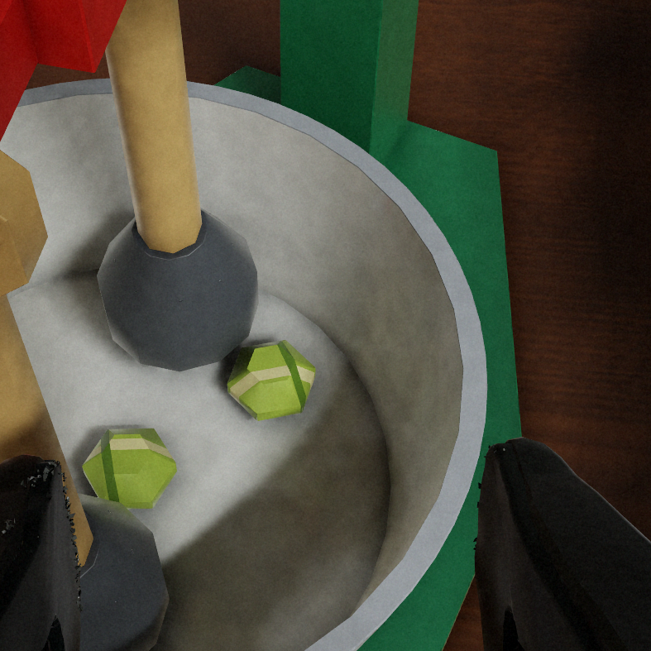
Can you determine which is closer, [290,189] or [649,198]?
[290,189]

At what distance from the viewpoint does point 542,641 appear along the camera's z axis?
78 mm

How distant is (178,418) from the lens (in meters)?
0.265

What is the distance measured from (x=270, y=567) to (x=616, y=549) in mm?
174

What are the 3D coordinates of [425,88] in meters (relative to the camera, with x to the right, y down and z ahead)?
(0.027, -0.065, 0.339)

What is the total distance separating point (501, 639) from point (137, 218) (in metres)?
0.160

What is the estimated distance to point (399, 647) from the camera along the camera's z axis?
0.803 feet

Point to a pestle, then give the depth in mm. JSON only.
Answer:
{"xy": [195, 266], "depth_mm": 243}

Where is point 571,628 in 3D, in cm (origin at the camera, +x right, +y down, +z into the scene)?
(1.4, 1.7, 7.2)

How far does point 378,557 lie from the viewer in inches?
9.76

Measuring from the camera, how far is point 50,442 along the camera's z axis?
17.5 cm

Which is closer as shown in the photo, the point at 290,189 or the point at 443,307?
the point at 443,307

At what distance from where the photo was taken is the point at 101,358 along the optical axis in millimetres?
273

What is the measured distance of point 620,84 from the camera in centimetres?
34.1

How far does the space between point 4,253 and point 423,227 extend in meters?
0.120

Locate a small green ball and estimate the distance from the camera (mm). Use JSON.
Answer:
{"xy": [271, 387], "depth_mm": 257}

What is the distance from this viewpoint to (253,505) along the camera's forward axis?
0.834 feet

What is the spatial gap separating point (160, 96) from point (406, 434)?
0.285 feet

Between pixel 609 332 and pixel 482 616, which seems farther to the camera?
pixel 609 332
